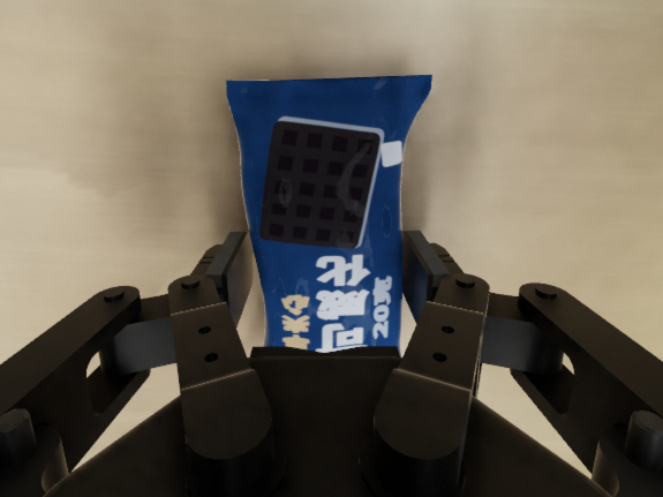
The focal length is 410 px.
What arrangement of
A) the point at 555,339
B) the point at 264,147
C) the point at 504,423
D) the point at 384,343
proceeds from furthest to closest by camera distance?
1. the point at 384,343
2. the point at 264,147
3. the point at 555,339
4. the point at 504,423

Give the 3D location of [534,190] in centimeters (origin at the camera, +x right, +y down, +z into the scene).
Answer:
(7.7, -2.4, 15.9)

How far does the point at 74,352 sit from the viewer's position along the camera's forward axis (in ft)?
0.29

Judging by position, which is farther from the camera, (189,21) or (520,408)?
(520,408)

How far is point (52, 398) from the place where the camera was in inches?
3.30

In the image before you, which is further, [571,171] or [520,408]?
[520,408]

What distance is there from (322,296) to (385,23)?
0.315 feet

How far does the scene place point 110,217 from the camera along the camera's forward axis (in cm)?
16.0

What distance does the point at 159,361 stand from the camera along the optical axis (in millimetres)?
113

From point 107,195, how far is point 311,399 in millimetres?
124

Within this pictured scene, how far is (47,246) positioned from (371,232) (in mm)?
131

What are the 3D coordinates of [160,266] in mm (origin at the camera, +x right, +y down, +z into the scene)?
(-70, 5, 169)

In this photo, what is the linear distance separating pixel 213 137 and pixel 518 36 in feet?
0.38

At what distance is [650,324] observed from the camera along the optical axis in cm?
18.4

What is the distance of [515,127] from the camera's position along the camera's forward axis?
0.487 ft

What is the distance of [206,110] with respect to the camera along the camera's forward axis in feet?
0.47

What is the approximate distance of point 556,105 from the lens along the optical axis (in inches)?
5.73
